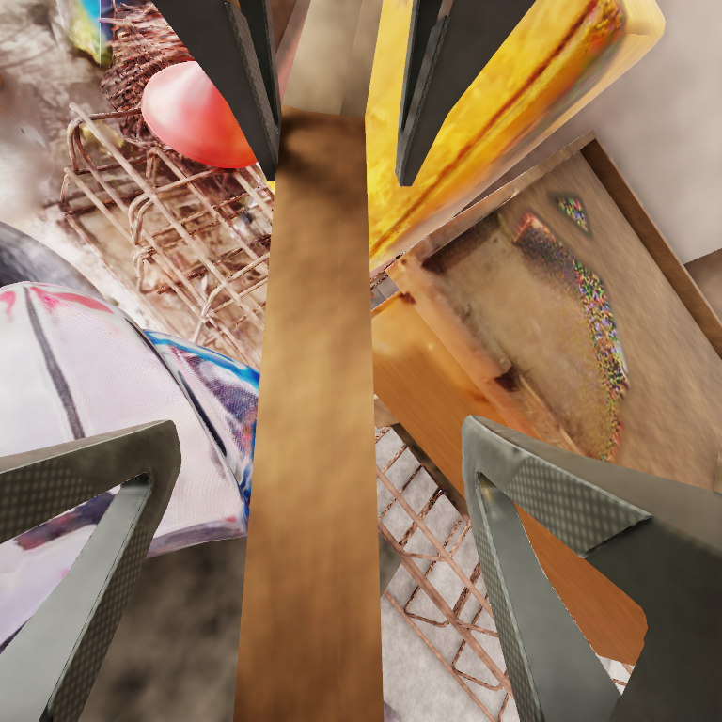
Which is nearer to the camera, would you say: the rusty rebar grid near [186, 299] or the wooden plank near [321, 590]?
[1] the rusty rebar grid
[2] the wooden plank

2

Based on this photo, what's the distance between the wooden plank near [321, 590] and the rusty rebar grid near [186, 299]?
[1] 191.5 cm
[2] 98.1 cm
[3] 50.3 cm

3

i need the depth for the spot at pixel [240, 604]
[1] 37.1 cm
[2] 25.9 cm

1

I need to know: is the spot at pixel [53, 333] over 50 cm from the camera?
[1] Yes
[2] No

2

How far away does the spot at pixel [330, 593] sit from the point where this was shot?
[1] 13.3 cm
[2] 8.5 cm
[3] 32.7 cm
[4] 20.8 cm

2

